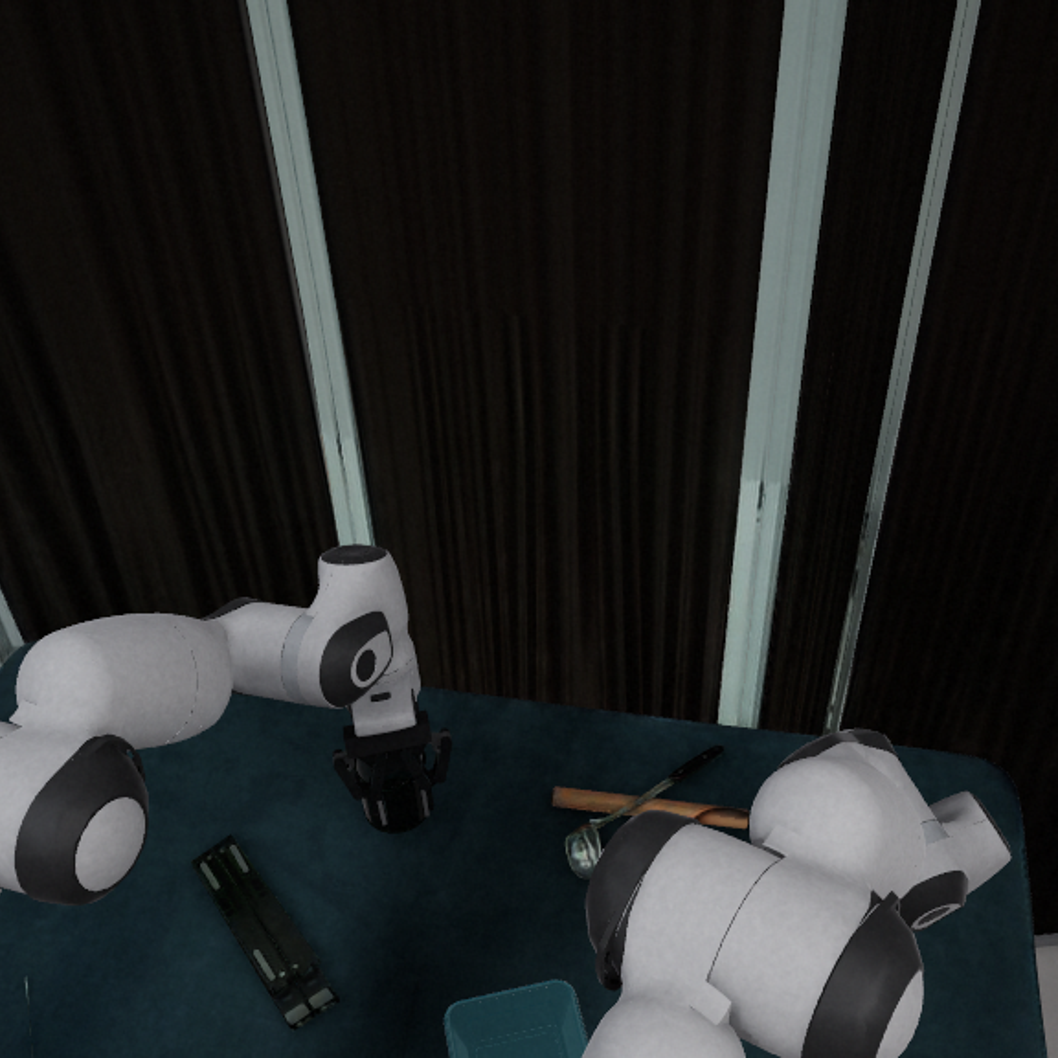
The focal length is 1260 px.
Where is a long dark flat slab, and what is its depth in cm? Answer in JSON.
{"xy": [270, 950], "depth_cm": 144.7}
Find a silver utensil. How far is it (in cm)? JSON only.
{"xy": [588, 844], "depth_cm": 152.0}
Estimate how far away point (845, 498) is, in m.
1.58
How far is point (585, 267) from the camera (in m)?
1.66
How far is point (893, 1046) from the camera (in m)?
0.73
